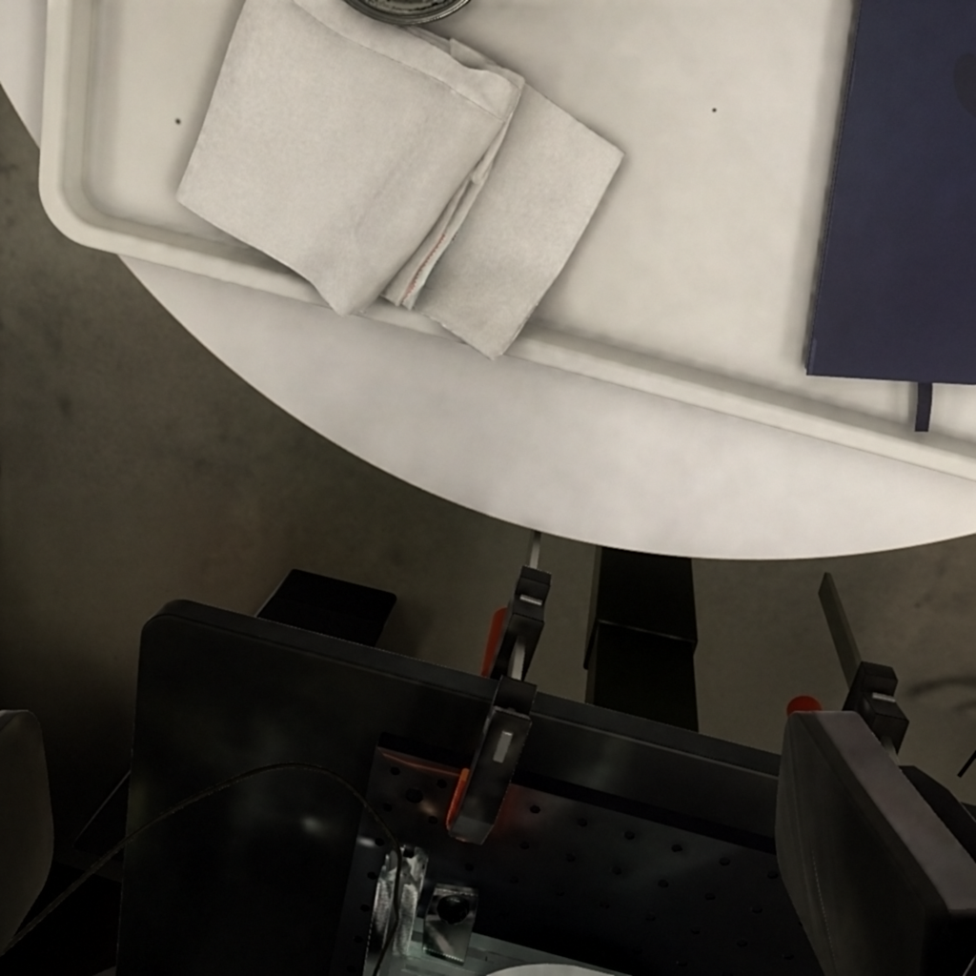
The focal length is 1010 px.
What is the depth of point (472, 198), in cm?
55.2
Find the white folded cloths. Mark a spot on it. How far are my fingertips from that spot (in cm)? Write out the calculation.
Where the fingertips would meet: pixel (420, 724), depth: about 12.9 cm
White folded cloths: pixel (356, 209), depth: about 54.5 cm
Forward = object depth - fingertip depth = 54.5 - 12.9 = 41.6 cm
Right of the fingertips: about -6.2 cm
Down from the fingertips: about -18.1 cm
Distance = sqrt(forward^2 + right^2 + down^2) = sqrt(41.6^2 + (-6.2)^2 + (-18.1)^2) = 45.8 cm
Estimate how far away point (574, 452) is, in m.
0.615
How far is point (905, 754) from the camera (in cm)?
151.2
